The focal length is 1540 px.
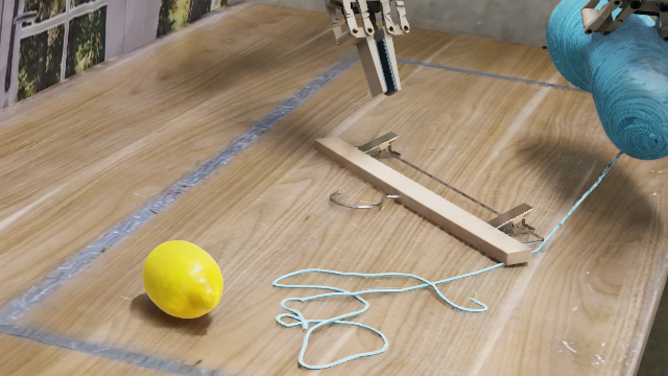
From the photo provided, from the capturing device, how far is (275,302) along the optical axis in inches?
49.50

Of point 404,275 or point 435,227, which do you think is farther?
point 435,227

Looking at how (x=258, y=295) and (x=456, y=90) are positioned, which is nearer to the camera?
(x=258, y=295)

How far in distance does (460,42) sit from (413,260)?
2.999ft

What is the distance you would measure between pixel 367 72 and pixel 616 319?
0.40 metres

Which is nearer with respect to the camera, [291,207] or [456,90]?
[291,207]

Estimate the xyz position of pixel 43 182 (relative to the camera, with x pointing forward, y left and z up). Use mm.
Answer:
(1485, 280, 6)

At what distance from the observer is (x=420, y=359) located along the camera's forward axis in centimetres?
117.7

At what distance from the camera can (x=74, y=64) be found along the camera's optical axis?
186.6cm

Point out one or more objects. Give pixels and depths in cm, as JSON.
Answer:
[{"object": "yellow lemon", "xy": [190, 282], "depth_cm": 117.3}, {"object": "wooden hanger bar", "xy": [383, 175], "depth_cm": 155.9}, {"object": "loose yarn", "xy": [323, 323], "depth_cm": 121.2}]

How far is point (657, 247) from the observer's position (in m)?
1.47

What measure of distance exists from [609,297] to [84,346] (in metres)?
0.47

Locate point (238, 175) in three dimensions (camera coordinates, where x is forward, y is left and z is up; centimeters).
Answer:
(155.9, 9.7, 1.2)

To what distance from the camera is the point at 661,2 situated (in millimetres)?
1465

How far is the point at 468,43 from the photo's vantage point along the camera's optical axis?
224.0 centimetres

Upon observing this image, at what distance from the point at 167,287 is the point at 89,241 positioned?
0.629ft

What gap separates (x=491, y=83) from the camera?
202.7 cm

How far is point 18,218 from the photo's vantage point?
1384mm
